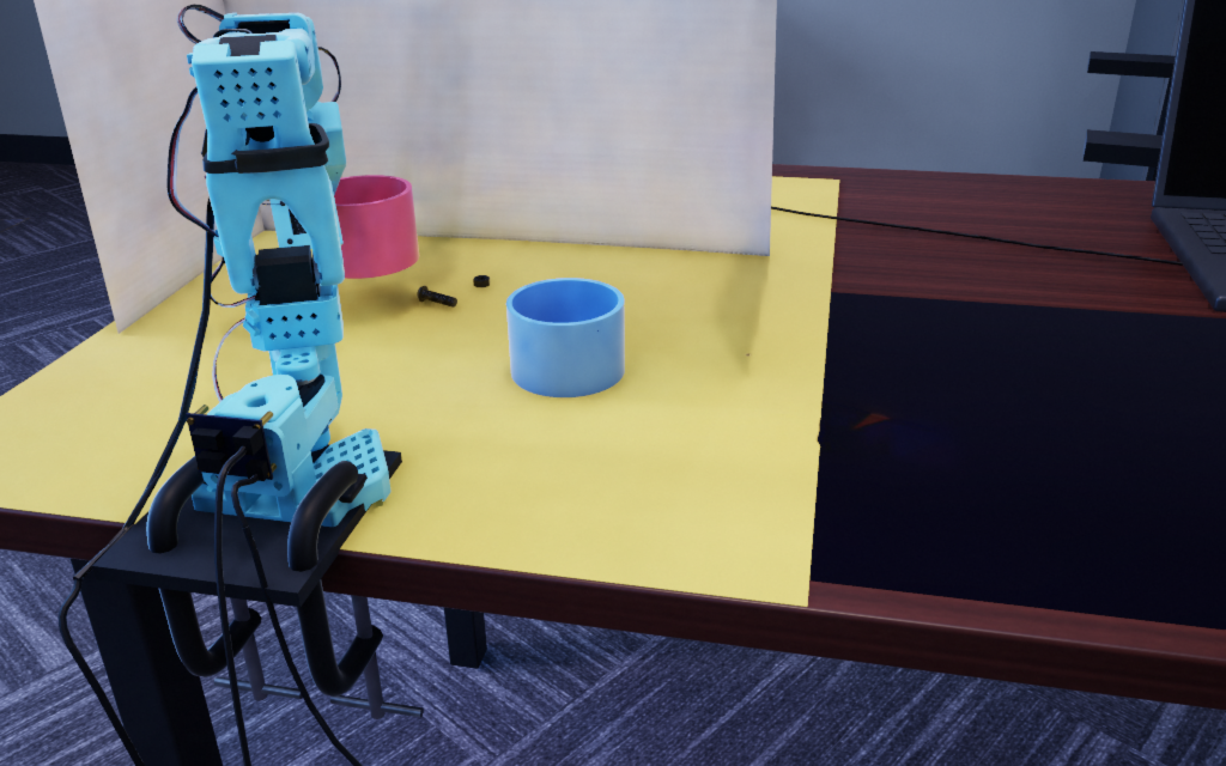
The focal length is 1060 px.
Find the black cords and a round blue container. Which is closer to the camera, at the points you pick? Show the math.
Black cords: pixel (302, 691), depth: about 55.3 cm
Round blue container: pixel (588, 350), depth: about 70.6 cm
Comparison: 55.3 < 70.6
Closer to the camera: black cords
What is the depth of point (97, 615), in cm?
74.6
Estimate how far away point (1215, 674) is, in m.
0.492
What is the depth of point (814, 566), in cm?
55.5
